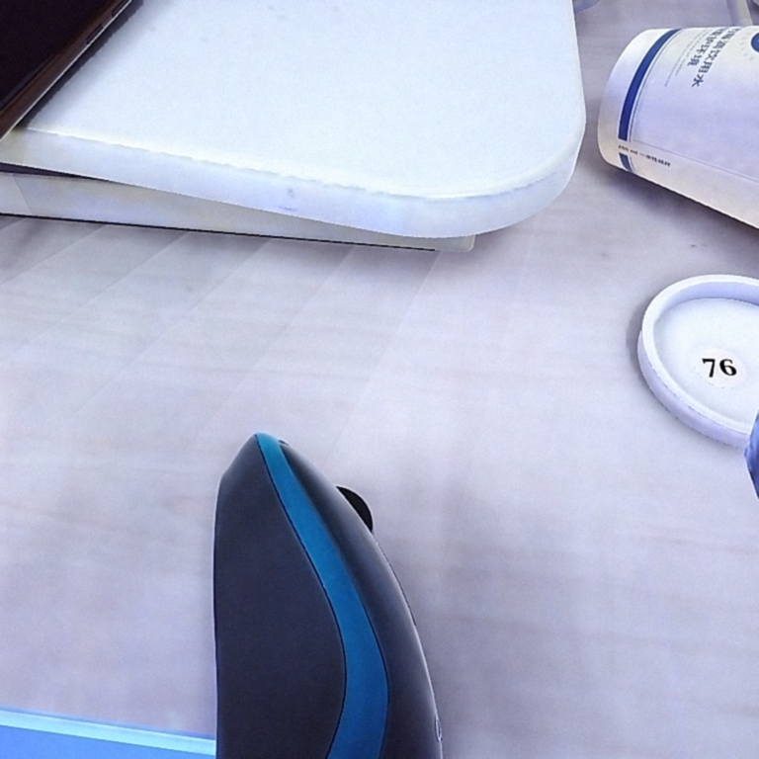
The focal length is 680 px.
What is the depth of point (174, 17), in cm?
24.6
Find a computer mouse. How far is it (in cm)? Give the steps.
Location: (310, 548)
Edge pixels: (212, 598), (404, 594)
Size in the image = √((404 - 212)² + (598 - 594)²) = 192 px
True size ≈ 3.7 cm
Distance from the camera = focal length · true size / size in the image = 680 · 3.7 / 192 = 13.1 cm
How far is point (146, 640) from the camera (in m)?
0.17
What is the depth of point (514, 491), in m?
0.20
